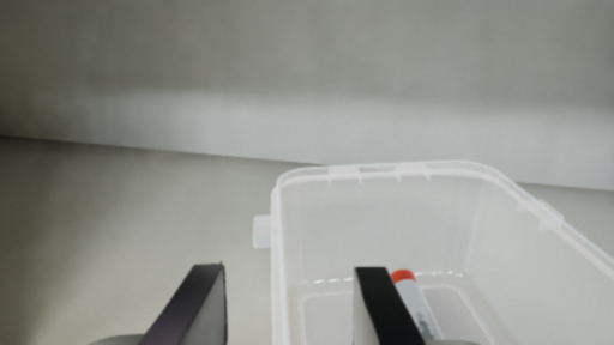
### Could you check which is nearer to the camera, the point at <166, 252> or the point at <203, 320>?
the point at <203, 320>

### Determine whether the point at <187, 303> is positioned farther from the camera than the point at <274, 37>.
no

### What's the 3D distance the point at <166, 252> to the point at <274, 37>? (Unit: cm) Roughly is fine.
approximately 22cm

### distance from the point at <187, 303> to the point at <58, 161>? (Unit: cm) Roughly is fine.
approximately 45cm

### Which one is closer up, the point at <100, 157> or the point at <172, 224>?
the point at <172, 224>

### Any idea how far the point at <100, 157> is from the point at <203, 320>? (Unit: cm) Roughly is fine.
approximately 44cm

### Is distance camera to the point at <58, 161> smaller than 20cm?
no

